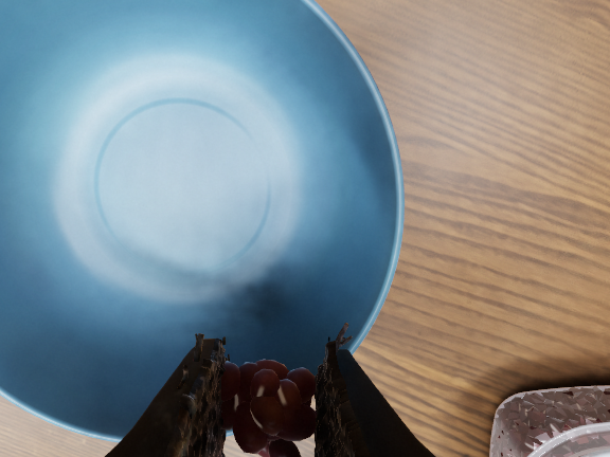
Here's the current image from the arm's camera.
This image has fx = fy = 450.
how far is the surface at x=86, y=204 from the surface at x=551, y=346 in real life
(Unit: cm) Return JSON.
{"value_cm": 26.6}
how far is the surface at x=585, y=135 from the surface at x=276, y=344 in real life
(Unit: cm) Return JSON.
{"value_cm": 19.4}
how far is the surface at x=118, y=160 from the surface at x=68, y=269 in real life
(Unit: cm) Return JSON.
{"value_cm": 5.6}
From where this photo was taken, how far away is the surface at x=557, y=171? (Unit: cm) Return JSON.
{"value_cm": 25.0}
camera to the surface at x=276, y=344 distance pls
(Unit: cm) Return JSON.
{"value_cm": 18.6}
